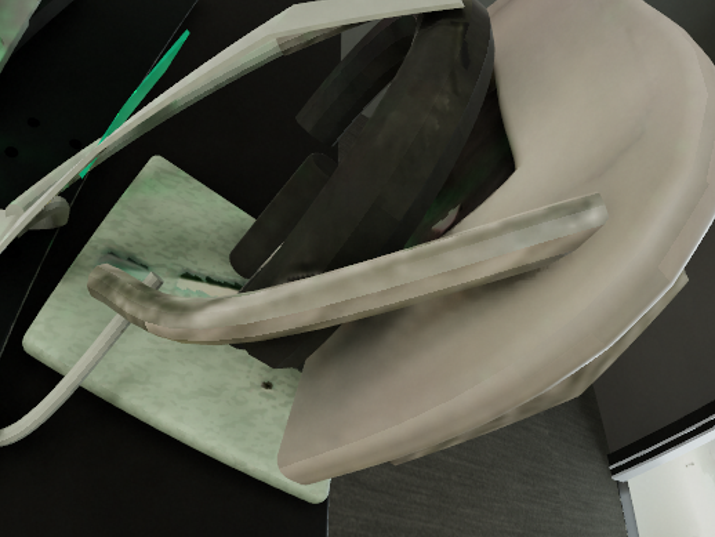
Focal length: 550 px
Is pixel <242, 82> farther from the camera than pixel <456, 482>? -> no
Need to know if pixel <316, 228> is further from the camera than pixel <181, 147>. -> no
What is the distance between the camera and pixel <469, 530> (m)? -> 1.486 meters
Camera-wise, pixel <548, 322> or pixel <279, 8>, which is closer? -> pixel <548, 322>
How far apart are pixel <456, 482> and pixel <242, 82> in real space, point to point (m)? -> 1.470 meters
